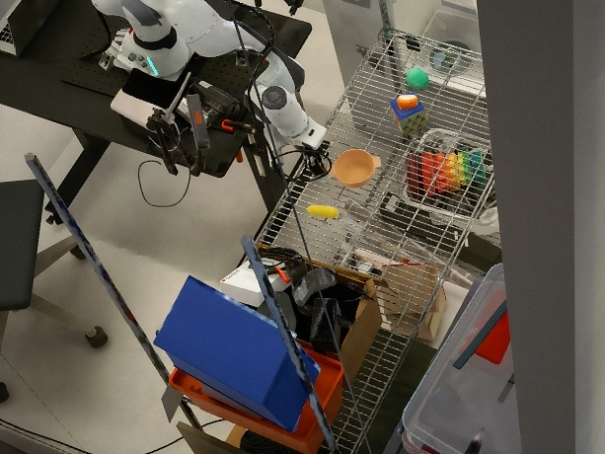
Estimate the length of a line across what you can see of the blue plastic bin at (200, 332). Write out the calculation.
True size ~ 21.5 cm
Edges: (220, 392), (263, 315)
Apparent size = sqrt((263 - 220)**2 + (392 - 315)**2) = 88 px
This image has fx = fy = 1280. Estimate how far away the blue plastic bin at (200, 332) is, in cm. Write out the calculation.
Distance from the camera = focal length * true size / apparent size = 1280 * 21.5 / 88 = 312.7 cm
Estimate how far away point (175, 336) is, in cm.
292.8
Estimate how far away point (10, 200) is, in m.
4.10
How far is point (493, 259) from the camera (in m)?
4.03
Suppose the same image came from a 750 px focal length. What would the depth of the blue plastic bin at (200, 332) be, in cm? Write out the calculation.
Distance from the camera = focal length * true size / apparent size = 750 * 21.5 / 88 = 183.2 cm
